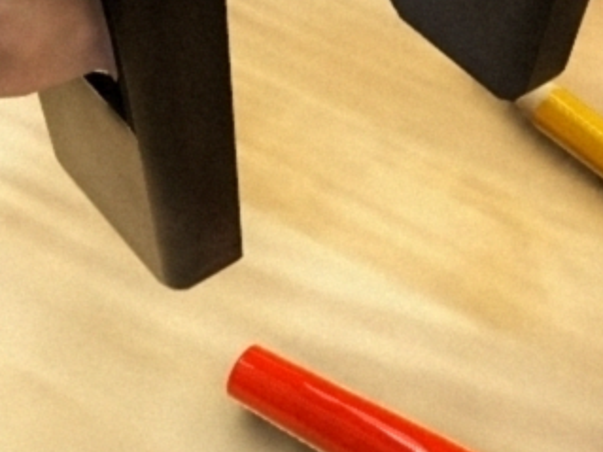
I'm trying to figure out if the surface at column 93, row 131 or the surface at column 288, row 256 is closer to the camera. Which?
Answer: the surface at column 93, row 131
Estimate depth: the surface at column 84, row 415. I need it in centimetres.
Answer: around 12.7 centimetres
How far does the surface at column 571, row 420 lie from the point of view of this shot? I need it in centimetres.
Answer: around 13.1 centimetres
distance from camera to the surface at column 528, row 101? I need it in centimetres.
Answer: around 16.5 centimetres
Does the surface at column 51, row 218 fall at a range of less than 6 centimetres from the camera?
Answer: no
